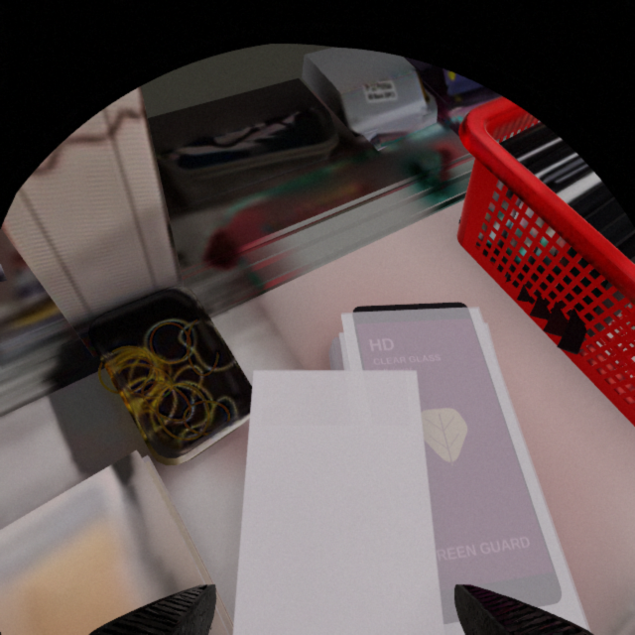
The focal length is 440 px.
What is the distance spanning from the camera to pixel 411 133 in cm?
43.5

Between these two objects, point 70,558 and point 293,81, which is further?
point 293,81

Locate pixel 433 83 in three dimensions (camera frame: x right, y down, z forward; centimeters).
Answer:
(11.3, -22.9, 43.4)

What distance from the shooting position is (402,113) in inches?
16.06

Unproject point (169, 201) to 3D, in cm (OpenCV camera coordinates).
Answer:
(-11.6, -9.0, 34.7)

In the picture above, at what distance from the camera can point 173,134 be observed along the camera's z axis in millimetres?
359

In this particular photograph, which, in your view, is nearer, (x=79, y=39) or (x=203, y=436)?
(x=79, y=39)

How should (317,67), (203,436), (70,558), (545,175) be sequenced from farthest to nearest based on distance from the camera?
(317,67) → (545,175) → (203,436) → (70,558)

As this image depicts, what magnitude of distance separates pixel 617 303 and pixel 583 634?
19.5 centimetres

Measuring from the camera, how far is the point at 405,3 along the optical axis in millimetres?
15

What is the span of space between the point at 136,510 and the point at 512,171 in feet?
0.898

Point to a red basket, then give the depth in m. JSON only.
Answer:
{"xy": [491, 166], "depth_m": 0.273}

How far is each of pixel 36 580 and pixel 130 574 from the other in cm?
3.8

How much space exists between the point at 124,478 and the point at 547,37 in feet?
0.775

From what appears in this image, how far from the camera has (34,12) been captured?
0.014 meters

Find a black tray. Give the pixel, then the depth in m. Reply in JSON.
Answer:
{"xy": [136, 327], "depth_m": 0.267}

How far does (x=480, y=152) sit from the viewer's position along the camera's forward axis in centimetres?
27.5

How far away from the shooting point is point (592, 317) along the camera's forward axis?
287 millimetres

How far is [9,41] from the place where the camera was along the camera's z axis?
1.4cm
